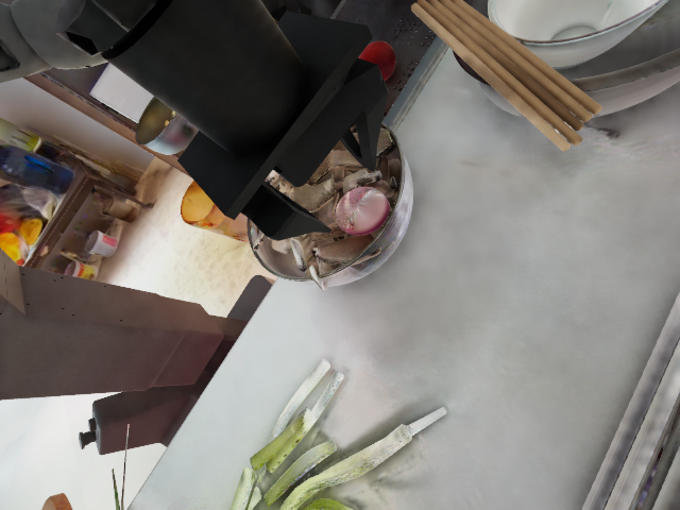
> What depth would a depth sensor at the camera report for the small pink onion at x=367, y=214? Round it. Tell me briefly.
The depth is 0.23 meters.
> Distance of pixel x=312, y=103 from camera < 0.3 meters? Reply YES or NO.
YES
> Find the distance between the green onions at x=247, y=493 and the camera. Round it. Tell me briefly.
Depth: 0.27 meters.
